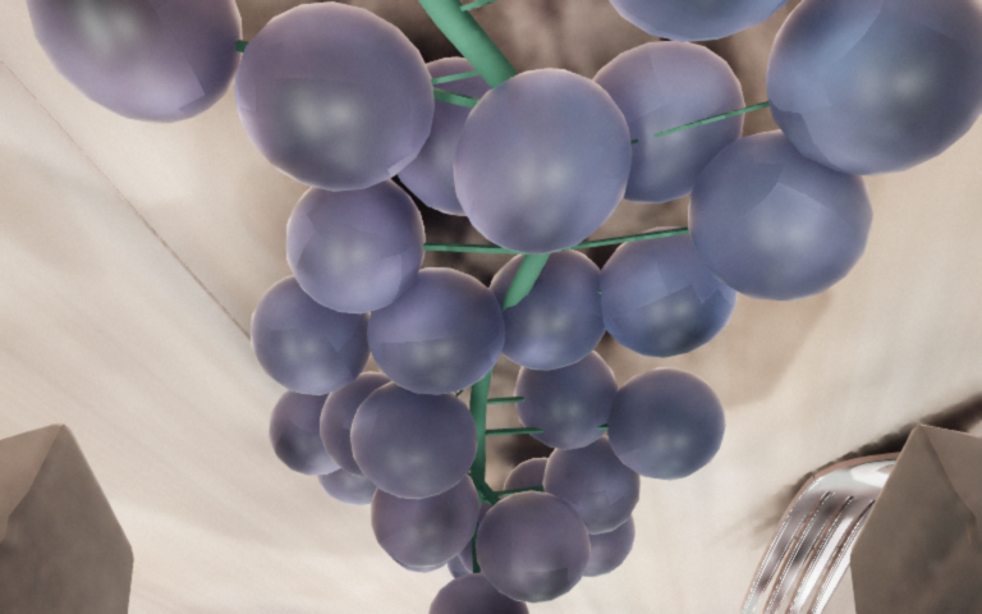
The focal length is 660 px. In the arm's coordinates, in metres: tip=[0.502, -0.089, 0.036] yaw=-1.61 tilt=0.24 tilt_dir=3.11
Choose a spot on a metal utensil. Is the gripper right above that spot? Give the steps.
Metal utensil: at (853, 489)
Where the gripper would land: (491, 316)
Offset right in the image ≈ 0.082 m
Offset up in the image ≈ -0.057 m
Image right, in the arm's axes = (cos(yaw), sin(yaw)) = (cos(-1.61), sin(-1.61)) = (-0.039, -0.999)
Image up, in the arm's axes = (-sin(yaw), cos(yaw)) = (0.999, -0.039)
Move = offset right × image right + offset up × image up = 0.082 × (-0.039, -0.999) + (-0.057) × (0.999, -0.039) = (-0.060, -0.080) m
New position = tip + move = (0.502, -0.089) + (-0.060, -0.080) = (0.442, -0.169) m
Distance to move = √((-0.060)² + (-0.080)²) = 0.100 m
Lined up (within 0.02 m)? 0.100 ≥ 0.02, so no
